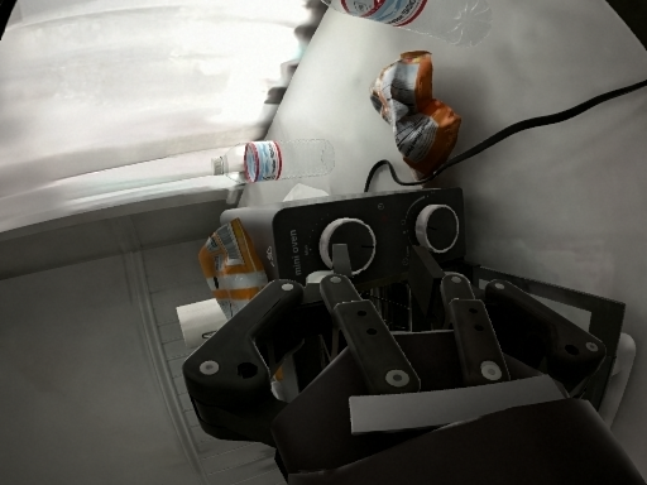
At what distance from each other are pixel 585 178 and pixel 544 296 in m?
0.101

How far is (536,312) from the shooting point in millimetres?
100

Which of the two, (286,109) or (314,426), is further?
(286,109)

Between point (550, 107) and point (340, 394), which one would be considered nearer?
point (340, 394)

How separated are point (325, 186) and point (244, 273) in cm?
33.4

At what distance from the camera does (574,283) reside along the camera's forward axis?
21.8 cm

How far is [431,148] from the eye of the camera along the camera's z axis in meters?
0.285

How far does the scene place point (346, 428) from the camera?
0.208ft

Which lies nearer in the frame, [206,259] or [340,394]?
[340,394]

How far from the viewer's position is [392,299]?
417 millimetres

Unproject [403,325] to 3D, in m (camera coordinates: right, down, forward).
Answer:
(0.105, 0.108, 0.404)

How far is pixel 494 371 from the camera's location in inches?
2.74

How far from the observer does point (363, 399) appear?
0.207ft

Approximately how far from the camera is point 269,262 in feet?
0.815

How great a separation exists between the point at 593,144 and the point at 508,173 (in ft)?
0.292

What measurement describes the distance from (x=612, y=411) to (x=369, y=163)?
411 millimetres

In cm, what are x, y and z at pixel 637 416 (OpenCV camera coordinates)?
(27.4, 15.1, 15.5)

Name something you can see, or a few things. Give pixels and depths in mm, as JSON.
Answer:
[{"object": "clear water bottle", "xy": [271, 161], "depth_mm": 456}, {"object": "orange packet", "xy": [427, 138], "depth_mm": 281}, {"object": "oven power cord", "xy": [536, 120], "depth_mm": 184}]
